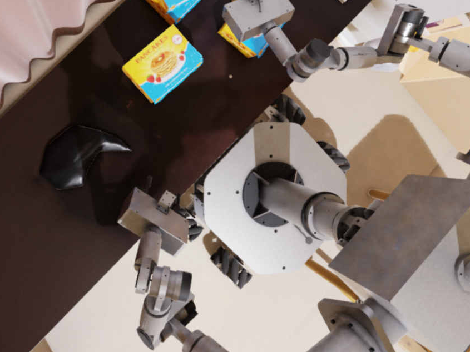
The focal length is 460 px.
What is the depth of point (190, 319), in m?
1.038
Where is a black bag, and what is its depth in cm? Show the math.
Location: (78, 156)
Edges: (44, 178), (107, 133)
Size in the image = √((107 − 44)² + (178 − 133)²) = 77 px
True size ≈ 20.0 cm
Distance from the camera = focal length × true size / size in the image = 460 × 20.0 / 77 = 119.5 cm
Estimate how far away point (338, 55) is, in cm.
102.1
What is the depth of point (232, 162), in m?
1.720
